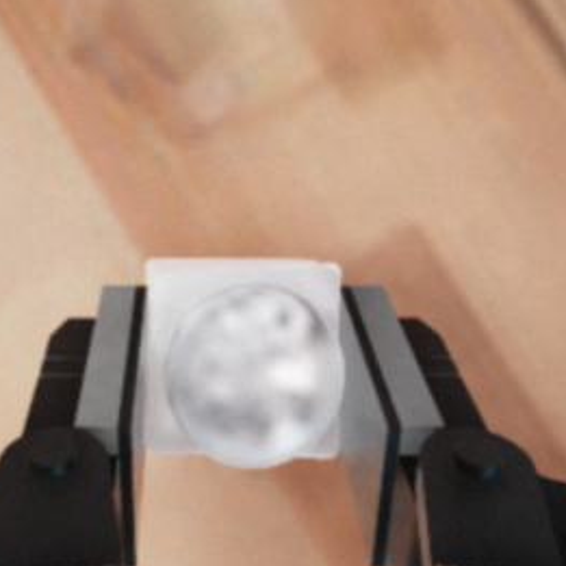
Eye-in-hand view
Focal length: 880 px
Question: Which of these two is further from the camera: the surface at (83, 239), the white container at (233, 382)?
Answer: The surface at (83, 239), it's more distant.

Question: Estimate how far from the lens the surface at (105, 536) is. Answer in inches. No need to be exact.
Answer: Its depth is about 3 in.

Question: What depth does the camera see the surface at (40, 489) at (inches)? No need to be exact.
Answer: About 4 in from the camera.

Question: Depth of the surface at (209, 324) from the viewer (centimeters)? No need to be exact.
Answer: Roughly 10 cm from the viewpoint.

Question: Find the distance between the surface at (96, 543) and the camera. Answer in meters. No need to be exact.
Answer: About 0.08 m.

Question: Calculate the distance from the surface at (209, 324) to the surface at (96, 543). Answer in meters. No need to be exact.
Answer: About 0.03 m, straight-line.

